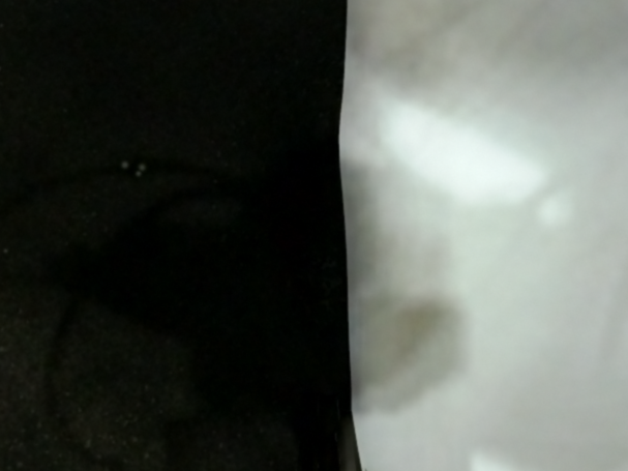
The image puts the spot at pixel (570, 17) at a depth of 0.112 meters.
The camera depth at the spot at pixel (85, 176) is 0.114 meters.
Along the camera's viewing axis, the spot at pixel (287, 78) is 0.102 meters out.
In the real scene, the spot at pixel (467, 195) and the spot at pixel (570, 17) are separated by 0.100 meters, point to point.
